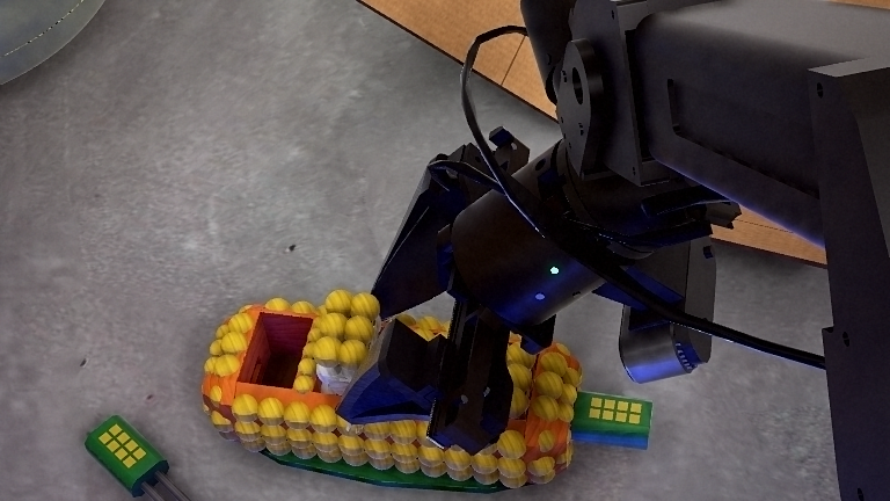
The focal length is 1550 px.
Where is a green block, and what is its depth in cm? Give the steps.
Position in the image: (150, 470)
Endpoints: (121, 485), (157, 450)
Span in the image = √((157 - 121)² + (485 - 450)²) = 50 px
Real span ≈ 2.3 cm
Distance from the camera = focal length × real span / span in the image = 1550 × 2.3 / 50 = 71.3 cm
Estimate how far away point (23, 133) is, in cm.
88.6
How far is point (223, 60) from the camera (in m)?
0.915
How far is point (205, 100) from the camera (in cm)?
89.5
